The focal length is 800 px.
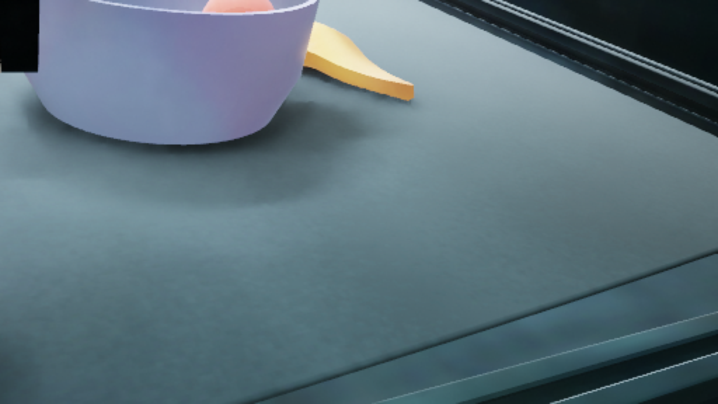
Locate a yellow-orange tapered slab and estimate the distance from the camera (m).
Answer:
[334,51], 0.398 m

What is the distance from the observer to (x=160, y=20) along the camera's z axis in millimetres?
261

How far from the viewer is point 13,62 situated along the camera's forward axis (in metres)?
0.12

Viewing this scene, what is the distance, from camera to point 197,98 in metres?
0.28

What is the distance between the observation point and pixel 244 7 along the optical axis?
1.038 feet

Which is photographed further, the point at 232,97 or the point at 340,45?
the point at 340,45

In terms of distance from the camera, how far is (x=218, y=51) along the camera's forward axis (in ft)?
0.90

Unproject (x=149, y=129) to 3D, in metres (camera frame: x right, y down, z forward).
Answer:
(-0.076, -0.026, 0.288)

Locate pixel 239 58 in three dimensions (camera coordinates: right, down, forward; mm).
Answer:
(-42, -51, 280)

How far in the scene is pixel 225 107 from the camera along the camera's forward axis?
28.9 cm

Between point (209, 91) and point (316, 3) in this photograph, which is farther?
point (316, 3)

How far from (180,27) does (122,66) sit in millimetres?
25

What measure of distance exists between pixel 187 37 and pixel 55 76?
0.169 feet

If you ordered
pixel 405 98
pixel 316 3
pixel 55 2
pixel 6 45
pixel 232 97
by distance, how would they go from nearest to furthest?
pixel 6 45
pixel 55 2
pixel 232 97
pixel 316 3
pixel 405 98

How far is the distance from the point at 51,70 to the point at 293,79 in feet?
0.29

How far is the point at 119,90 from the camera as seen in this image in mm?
274

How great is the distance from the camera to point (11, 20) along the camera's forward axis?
11.0cm
